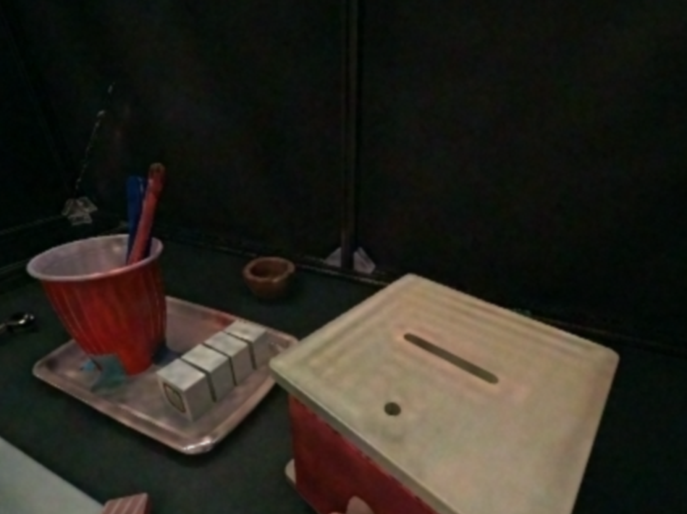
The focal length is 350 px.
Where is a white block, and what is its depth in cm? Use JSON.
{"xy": [222, 370], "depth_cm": 29.4}
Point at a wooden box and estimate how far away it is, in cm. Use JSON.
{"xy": [476, 396], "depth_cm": 17.6}
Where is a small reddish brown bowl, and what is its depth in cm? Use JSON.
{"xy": [261, 270], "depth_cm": 48.7}
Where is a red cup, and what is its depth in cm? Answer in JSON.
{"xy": [115, 322], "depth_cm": 29.0}
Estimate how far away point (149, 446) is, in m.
0.270
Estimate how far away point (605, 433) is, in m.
0.285
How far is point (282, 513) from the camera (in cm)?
22.9
